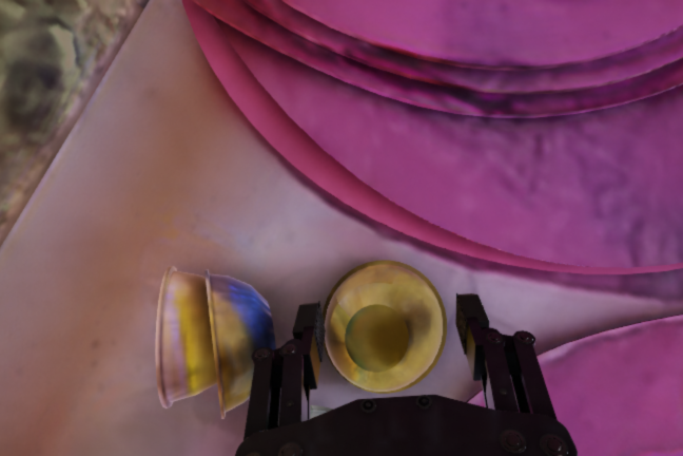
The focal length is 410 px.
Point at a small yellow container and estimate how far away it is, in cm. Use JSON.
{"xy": [406, 338], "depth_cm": 17.0}
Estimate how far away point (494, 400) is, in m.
0.125
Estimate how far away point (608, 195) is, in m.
0.190
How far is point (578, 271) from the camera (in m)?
0.194
